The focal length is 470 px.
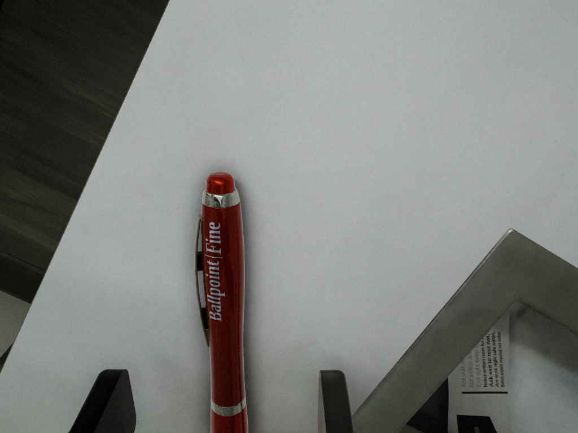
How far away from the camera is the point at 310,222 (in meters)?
0.146

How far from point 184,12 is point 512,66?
0.291 feet

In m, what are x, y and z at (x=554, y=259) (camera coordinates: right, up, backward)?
(0.084, -0.014, -0.150)

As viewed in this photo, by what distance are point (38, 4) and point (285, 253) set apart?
997mm

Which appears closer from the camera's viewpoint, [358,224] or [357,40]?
[357,40]

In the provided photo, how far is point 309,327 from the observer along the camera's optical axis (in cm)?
16.0

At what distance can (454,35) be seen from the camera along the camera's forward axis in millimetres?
126

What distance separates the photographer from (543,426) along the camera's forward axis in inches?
14.91

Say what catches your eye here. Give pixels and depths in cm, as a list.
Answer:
- red pen (228, 329): 14.5 cm

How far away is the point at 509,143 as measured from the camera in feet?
0.449

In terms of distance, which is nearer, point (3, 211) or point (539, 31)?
point (539, 31)

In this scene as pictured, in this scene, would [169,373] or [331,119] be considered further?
[169,373]

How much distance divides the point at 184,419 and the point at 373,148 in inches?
4.71

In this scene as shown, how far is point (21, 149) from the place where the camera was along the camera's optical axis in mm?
1022

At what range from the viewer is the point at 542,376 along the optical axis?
1.175ft

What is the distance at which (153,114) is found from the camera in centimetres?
13.3

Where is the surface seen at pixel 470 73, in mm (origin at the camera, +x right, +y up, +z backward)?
(49, 39, -129)

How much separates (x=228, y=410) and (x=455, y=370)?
0.251 m
